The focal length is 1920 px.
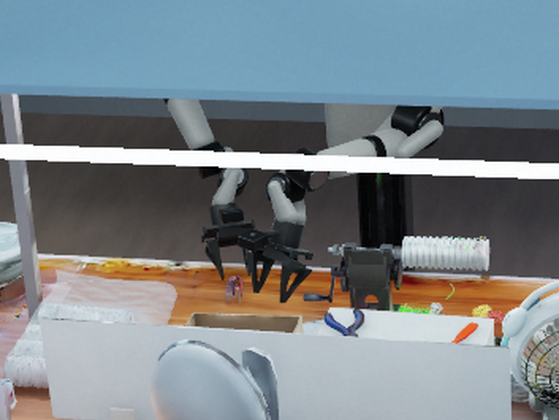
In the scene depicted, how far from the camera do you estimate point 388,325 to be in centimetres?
336.7

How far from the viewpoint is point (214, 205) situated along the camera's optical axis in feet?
12.389

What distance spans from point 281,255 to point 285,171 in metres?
0.154

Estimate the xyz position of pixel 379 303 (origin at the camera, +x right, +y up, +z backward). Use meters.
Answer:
(0.187, -0.175, -3.584)

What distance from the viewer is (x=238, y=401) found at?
3029 millimetres

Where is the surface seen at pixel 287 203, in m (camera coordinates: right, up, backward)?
(0.014, 0.011, -3.486)

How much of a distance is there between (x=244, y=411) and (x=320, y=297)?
629 mm

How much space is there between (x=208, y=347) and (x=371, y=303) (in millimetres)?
665

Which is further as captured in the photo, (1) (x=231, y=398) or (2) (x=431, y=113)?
(2) (x=431, y=113)

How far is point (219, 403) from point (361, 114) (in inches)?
37.41

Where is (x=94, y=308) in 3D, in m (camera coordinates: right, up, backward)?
(-0.349, -0.185, -3.601)

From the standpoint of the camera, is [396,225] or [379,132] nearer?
[379,132]

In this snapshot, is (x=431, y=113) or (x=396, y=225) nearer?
(x=431, y=113)

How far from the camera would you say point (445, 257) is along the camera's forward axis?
347.3 centimetres

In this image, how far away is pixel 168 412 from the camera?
123.91 inches

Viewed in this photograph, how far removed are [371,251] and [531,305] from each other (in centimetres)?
43.3

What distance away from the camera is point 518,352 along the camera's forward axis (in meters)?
3.186

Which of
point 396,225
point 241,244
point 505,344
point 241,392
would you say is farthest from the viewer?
point 396,225

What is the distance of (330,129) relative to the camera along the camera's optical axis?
3854mm

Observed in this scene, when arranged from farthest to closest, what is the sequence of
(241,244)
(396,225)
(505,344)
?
(396,225) → (241,244) → (505,344)

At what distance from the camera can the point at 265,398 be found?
3.086 metres

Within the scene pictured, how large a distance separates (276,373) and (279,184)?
52.4 centimetres

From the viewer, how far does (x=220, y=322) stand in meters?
3.321
